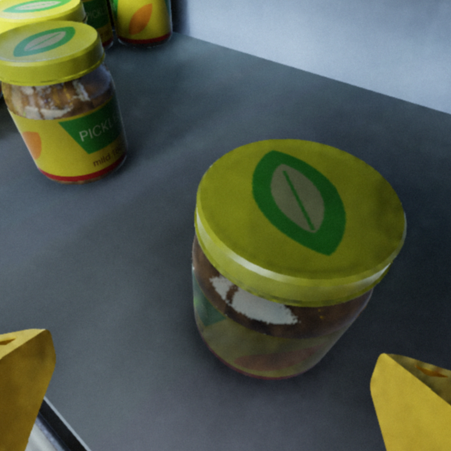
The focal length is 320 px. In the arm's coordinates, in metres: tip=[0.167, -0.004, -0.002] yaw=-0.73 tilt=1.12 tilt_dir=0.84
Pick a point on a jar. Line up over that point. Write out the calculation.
Jar: pixel (322, 207)
Where the gripper would land: (208, 398)
Error right in the picture ≈ 0.032 m
Error up in the picture ≈ 0.038 m
Picture right, in the arm's axes = (cos(yaw), sin(yaw)) = (cos(-0.73), sin(-0.73)) = (0.745, -0.667)
Picture up, in the arm's axes = (-sin(yaw), cos(yaw)) = (0.667, 0.745)
Move = error right · picture right + error up · picture up = 0.032 · (0.745, -0.667) + 0.038 · (0.667, 0.745) = (0.049, 0.007) m
Goal = tip + move = (0.167, -0.004) + (0.049, 0.007) = (0.216, 0.003) m
Length of the move = √(0.049² + 0.007²) = 0.049 m
Lined up already (within 0.02 m)? 0.049 ≥ 0.02, so no
